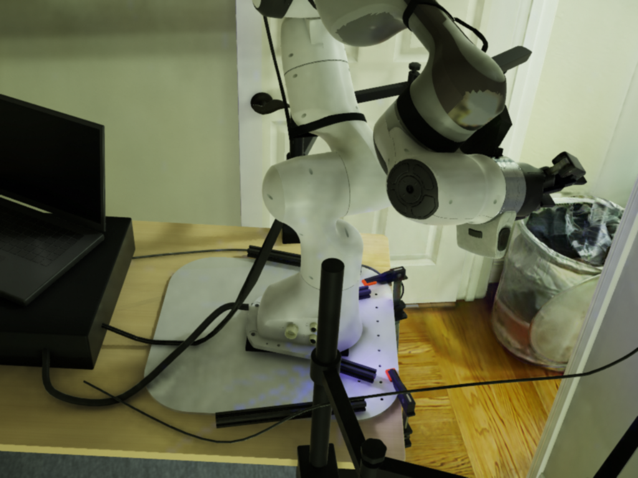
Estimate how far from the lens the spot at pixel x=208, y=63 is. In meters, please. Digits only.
2.28

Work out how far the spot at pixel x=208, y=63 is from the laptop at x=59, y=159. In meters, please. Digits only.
0.89

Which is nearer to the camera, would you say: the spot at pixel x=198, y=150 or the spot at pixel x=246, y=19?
spot at pixel x=246, y=19

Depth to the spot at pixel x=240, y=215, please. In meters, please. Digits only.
2.65

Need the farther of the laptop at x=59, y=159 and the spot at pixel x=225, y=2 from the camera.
spot at pixel x=225, y=2

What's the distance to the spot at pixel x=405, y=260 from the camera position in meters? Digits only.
2.70

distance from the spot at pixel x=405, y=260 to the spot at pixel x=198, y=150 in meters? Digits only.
0.83

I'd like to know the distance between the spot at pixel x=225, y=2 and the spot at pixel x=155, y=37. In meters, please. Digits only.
0.23

